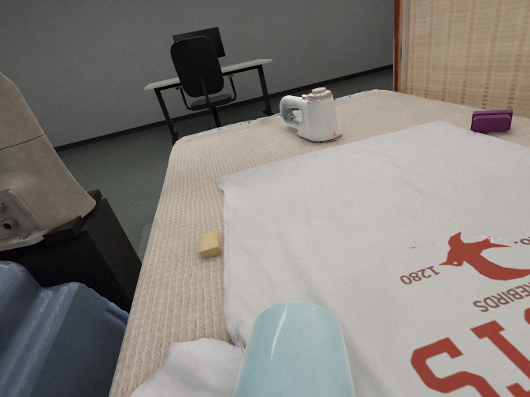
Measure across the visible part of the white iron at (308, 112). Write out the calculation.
Physical span ~ 11.3 cm
Opposite edges: (306, 95), (313, 143)
Apparent span = sqrt((313 - 306)**2 + (143 - 95)**2) = 49 px
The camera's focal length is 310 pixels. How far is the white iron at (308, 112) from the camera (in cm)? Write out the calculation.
Depth = focal length * physical span / apparent span = 310 * 11.3 / 49 = 71.5 cm
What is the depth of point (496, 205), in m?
0.364
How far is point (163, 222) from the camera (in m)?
0.491
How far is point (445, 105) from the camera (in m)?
0.756
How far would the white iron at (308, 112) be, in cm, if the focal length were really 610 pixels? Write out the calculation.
Depth = focal length * physical span / apparent span = 610 * 11.3 / 49 = 140.7 cm
